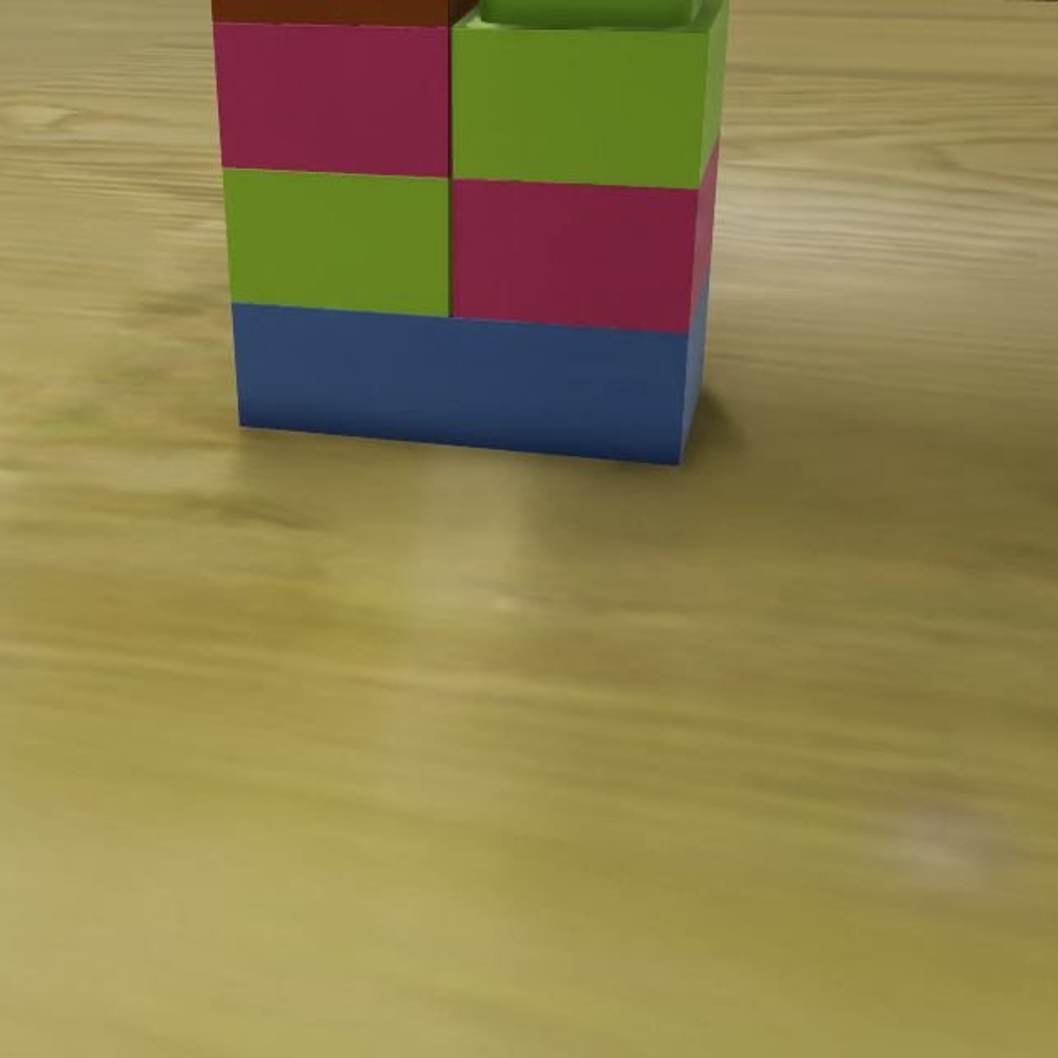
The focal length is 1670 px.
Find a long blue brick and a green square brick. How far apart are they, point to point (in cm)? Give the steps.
Long blue brick: pixel (392, 366), depth ≈ 23.3 cm
Green square brick: pixel (273, 245), depth ≈ 23.0 cm
Difference across the image ≈ 2.3 cm
Depth difference = 23.3 - 23.0 = 0.3 cm
Straight-line distance = √(difference across the image² + depth difference²) = √(2.3² + 0.3²) = 2.3 cm
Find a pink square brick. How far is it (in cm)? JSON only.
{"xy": [660, 258], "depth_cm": 21.5}
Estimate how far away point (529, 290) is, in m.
0.222
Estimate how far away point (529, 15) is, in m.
0.209
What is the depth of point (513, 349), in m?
0.227
